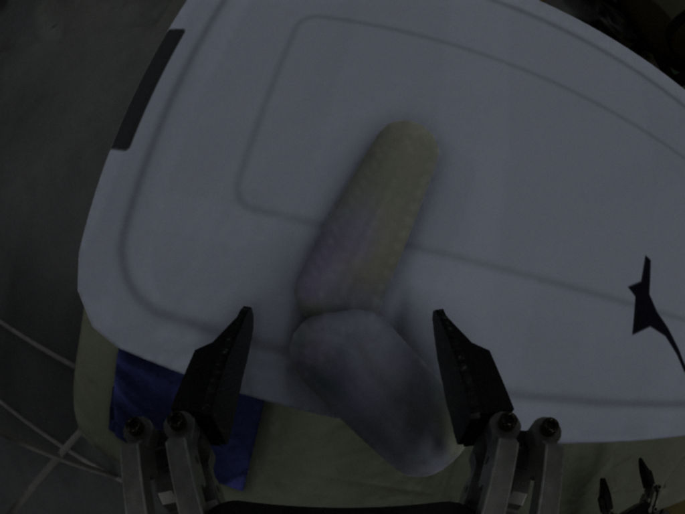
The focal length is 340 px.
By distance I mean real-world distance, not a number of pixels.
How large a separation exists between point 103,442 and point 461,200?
0.736 m

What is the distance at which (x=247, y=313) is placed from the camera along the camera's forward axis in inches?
5.12

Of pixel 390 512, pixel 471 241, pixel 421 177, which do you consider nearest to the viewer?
pixel 390 512

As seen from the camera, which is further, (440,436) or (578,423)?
(578,423)

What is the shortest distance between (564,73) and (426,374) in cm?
23.9

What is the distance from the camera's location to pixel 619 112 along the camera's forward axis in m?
0.195

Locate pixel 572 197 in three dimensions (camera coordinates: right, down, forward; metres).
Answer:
(0.149, -0.039, 0.186)

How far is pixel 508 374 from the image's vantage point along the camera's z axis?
17.4 cm

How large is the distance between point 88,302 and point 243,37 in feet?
0.670

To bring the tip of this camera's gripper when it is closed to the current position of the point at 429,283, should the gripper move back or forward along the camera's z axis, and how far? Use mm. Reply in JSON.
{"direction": "forward", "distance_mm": 31}

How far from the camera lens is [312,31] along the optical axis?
0.197 m

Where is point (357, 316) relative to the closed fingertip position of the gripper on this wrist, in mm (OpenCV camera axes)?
(7, 4, -3)

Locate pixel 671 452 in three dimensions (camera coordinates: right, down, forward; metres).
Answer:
(0.848, 0.504, 0.484)

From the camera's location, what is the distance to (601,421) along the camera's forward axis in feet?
0.557

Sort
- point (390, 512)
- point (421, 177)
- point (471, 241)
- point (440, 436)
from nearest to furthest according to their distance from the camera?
point (390, 512) → point (440, 436) → point (421, 177) → point (471, 241)

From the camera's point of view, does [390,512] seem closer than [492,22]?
Yes

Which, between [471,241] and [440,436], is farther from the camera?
[471,241]

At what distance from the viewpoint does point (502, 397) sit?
0.091 metres

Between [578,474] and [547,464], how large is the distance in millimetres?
728

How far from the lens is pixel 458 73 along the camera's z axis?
0.194m

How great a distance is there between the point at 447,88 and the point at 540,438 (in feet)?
0.643

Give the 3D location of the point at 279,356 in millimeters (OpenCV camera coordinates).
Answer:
(-33, 53, 175)

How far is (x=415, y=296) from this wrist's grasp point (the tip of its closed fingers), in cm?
4.9

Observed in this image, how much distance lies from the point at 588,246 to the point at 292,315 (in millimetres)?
189

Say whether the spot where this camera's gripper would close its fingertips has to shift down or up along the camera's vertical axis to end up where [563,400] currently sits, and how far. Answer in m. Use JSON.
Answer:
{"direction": "down", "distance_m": 0.068}

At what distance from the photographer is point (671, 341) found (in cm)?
17.5

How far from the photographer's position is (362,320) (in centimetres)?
14.5
